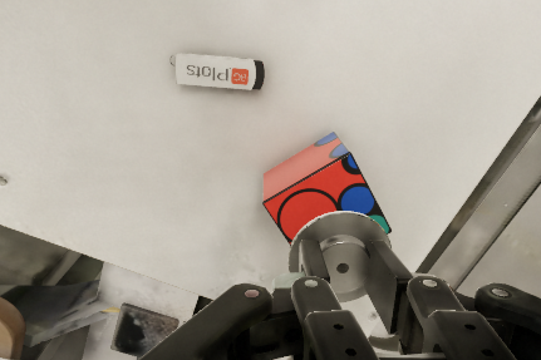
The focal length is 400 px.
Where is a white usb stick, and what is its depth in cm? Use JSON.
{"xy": [241, 70], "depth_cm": 23.9}
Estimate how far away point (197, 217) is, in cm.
29.2
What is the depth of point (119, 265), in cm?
31.1
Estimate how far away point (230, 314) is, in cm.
10.6
